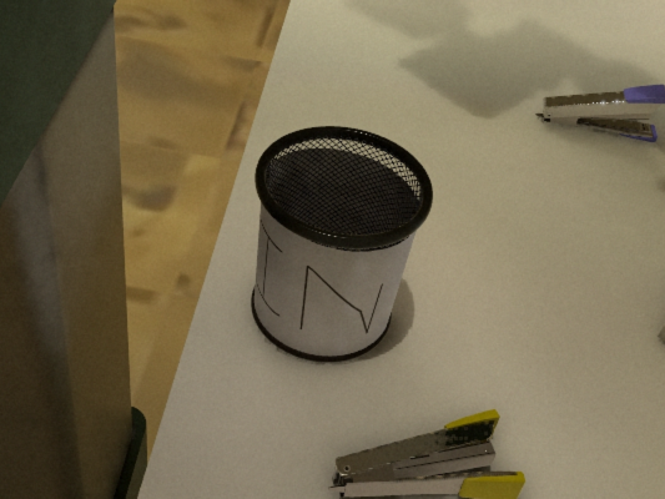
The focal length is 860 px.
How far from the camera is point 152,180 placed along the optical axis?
2.149 meters

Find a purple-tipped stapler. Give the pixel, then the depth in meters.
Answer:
[640,102], 0.658 meters

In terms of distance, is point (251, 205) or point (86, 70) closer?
point (86, 70)

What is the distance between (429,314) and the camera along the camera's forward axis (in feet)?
1.692

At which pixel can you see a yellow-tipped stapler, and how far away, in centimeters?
(412,459), 42.4 centimeters

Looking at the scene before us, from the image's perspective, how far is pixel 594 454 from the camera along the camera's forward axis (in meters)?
0.459

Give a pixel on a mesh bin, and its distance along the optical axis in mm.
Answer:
(349, 256), 419 mm

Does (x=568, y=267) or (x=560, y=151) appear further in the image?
(x=560, y=151)

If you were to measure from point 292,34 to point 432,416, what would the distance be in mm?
390

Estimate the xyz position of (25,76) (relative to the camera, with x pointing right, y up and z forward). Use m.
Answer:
(-0.084, 0.047, 0.236)

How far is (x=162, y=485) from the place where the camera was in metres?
0.411

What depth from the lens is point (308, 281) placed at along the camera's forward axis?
1.426 ft

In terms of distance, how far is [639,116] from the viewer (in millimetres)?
671

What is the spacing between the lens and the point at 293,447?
437mm

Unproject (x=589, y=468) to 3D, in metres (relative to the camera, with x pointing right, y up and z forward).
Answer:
(0.134, -0.114, 0.452)

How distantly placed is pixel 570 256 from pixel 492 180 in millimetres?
84

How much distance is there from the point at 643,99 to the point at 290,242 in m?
0.363

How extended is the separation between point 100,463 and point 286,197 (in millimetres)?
207

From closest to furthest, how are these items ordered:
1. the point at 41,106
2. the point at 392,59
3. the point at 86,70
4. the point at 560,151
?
the point at 41,106 < the point at 86,70 < the point at 560,151 < the point at 392,59

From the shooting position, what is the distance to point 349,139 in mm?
472
